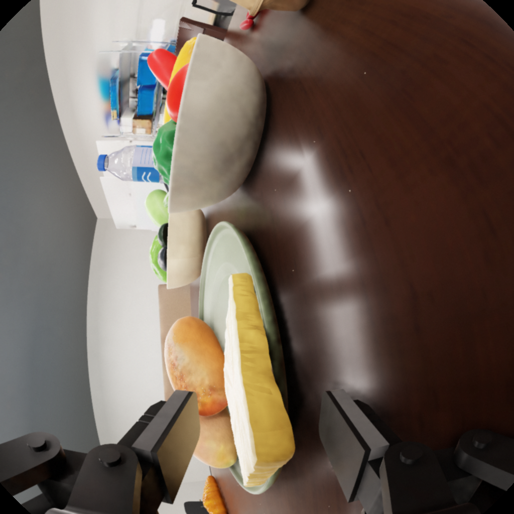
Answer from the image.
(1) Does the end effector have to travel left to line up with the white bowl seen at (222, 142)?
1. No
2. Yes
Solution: 2.
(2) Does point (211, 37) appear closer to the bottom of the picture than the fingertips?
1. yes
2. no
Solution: 2.
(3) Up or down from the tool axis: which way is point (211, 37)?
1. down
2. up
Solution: 2.
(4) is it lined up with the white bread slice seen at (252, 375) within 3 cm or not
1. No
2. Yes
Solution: 2.
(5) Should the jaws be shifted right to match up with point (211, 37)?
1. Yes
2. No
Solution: 2.
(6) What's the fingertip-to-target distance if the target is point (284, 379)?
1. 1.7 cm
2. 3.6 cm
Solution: 2.
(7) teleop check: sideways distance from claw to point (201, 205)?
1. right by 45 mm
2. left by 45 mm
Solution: 2.
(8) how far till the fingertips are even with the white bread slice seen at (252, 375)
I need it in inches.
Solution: 0.4 in
